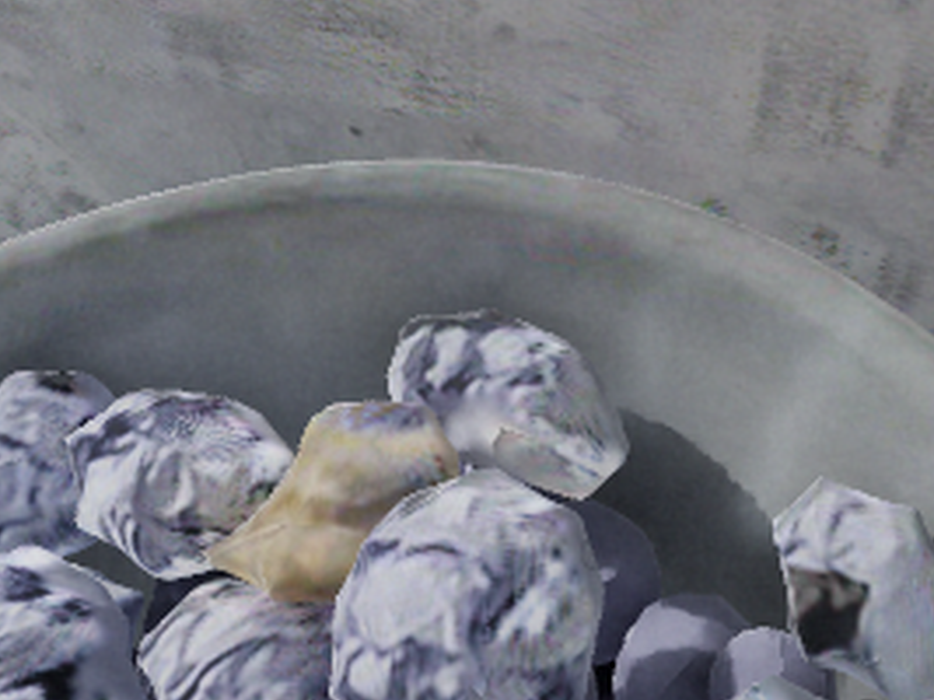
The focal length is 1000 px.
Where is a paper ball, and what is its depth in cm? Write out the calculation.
Position in the image: (418, 656)
Opposite edges: (343, 588), (594, 636)
Span in the image = √((594 − 343)² + (636 − 588)²) = 256 px
True span ≈ 4.0 cm
Distance = focal length × true span ÷ span in the image = 1000 × 4.0 ÷ 256 = 15.6 cm
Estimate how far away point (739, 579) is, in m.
0.262
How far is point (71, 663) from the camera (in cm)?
17.8
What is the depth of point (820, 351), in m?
0.223
